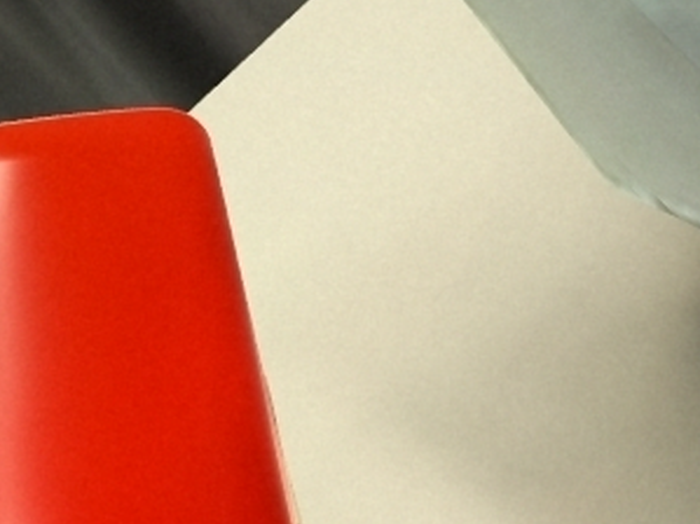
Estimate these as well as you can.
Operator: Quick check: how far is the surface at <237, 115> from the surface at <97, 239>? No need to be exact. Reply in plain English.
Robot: Best guess: 75 cm.
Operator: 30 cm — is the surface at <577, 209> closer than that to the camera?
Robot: No
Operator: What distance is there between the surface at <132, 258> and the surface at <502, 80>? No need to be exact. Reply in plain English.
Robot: I get 55 cm.
